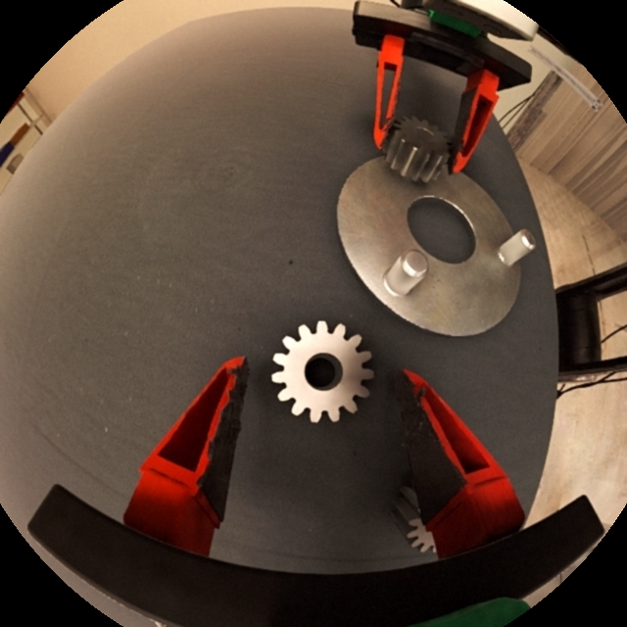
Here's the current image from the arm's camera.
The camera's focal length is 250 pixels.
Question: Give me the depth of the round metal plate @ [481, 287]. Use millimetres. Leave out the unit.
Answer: 129

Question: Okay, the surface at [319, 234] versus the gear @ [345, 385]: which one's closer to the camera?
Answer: gear @ [345, 385]

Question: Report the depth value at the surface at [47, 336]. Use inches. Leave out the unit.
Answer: 5

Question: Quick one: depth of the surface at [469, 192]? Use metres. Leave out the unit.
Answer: 0.15

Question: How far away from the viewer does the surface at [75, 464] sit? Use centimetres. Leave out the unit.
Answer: 10

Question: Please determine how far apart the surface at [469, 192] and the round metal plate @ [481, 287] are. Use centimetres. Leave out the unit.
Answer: 8

